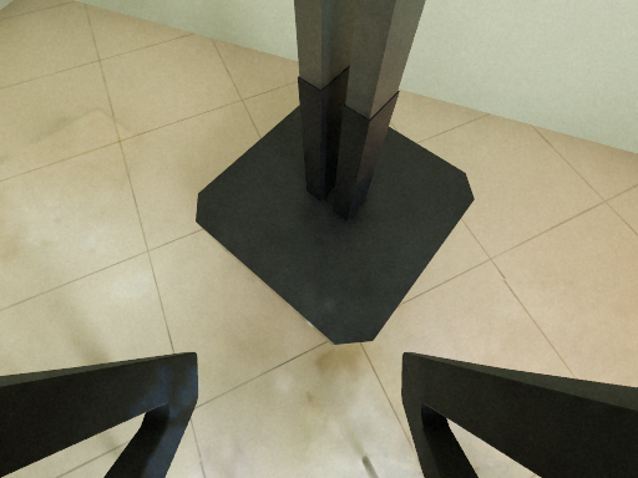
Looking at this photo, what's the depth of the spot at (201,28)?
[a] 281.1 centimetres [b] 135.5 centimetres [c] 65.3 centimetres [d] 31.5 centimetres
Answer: b
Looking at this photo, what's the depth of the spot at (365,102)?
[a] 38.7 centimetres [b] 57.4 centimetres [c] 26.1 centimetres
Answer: a
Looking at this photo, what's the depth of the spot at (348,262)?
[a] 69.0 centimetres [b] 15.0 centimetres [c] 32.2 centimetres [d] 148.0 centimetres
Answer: a
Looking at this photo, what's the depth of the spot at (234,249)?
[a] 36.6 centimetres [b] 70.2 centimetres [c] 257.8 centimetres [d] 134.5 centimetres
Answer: b
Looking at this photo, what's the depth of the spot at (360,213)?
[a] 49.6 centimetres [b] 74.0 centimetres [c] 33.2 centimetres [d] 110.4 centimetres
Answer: b
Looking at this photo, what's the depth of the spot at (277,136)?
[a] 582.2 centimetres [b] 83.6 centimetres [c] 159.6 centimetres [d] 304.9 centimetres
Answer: b
